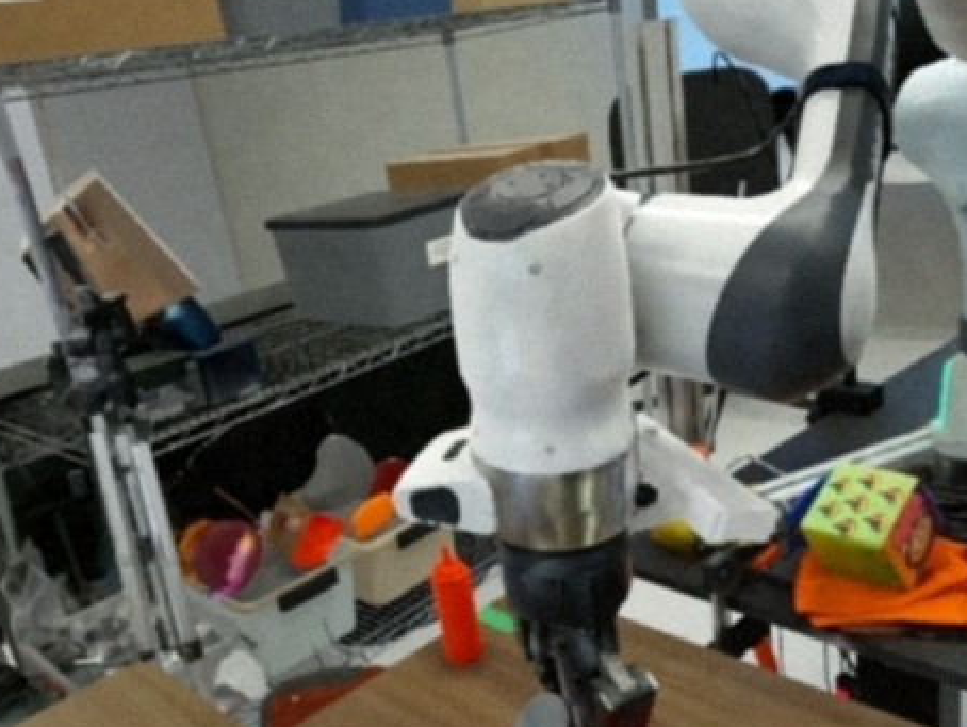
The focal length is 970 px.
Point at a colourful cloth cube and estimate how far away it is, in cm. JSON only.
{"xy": [850, 521], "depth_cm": 82.7}
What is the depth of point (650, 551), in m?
1.029
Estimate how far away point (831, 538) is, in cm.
83.4
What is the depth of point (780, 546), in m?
0.972
